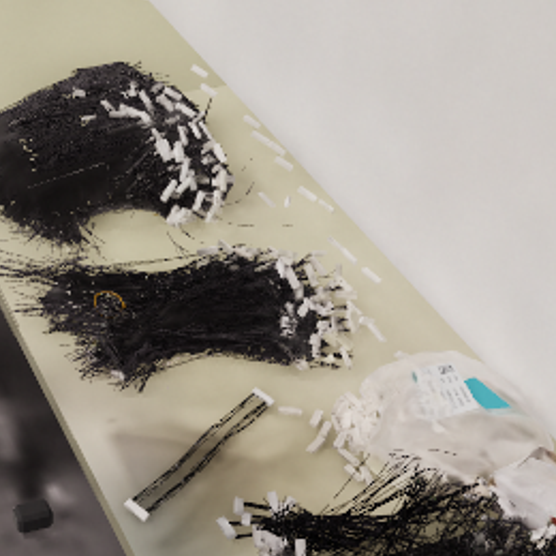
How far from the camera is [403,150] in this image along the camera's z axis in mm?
2262

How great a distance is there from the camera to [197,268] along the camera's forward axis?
7.490 ft

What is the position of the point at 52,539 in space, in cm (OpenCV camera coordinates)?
(-43.2, 50.3, 283.8)

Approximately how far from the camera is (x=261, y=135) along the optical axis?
8.511 feet

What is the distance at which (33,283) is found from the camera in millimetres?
2244

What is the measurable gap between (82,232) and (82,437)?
1.659ft

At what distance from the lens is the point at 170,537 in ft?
5.96

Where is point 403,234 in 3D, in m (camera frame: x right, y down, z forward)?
(0.190, -0.067, 2.311)

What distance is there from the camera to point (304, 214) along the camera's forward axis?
2.46 meters

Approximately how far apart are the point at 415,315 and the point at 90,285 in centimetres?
48.7

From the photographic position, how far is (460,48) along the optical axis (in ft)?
6.77

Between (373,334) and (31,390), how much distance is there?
48.16 inches

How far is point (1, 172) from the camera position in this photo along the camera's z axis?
2427 mm

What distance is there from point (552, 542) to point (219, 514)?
40.0 centimetres

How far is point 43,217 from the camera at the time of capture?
7.715ft

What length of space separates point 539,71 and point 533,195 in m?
0.17

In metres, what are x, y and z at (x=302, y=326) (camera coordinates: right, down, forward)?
(0.034, 0.068, 2.136)
